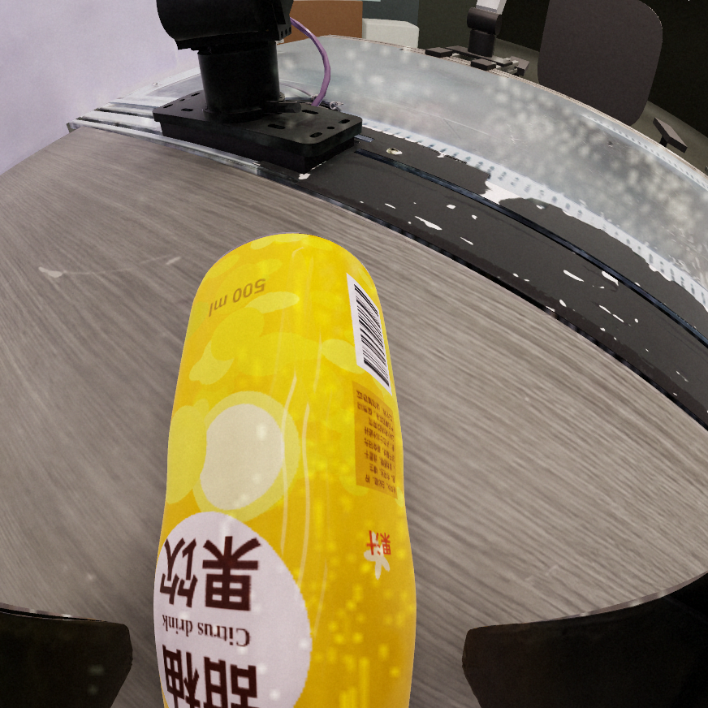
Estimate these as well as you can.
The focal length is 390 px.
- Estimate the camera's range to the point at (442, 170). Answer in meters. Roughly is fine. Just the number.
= 0.26
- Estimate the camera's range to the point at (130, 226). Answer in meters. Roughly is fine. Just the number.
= 0.22
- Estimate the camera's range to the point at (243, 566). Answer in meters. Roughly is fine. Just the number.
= 0.06
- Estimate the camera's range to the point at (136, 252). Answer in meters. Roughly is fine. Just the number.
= 0.20
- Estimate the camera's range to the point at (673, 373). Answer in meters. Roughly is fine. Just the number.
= 0.17
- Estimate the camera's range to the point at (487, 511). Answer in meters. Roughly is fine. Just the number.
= 0.13
